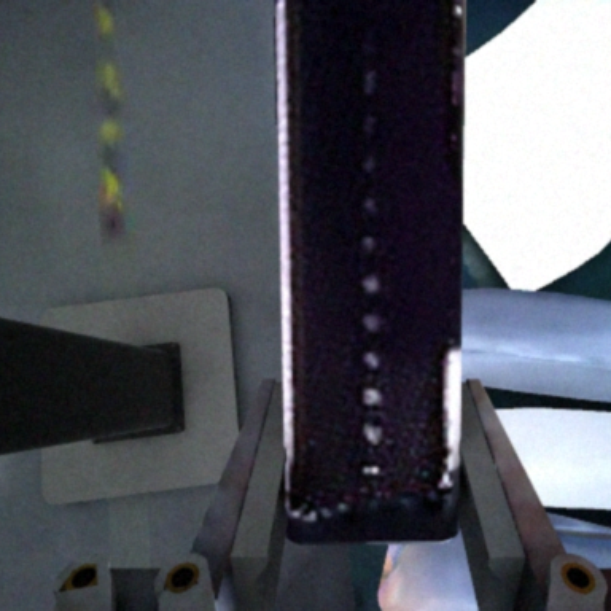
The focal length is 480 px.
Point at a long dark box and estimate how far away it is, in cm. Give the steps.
Pixel: (347, 314)
Opposite edges: (280, 272), (462, 272)
Span in the image = 462 - 280 = 182 px
Real span: about 4.7 cm
Depth = focal length * real span / span in the image = 480 * 4.7 / 182 = 12.4 cm
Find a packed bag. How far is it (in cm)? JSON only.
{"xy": [541, 360], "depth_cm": 23.6}
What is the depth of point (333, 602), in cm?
99.2
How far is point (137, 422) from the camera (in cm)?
85.1
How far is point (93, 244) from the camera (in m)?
1.138
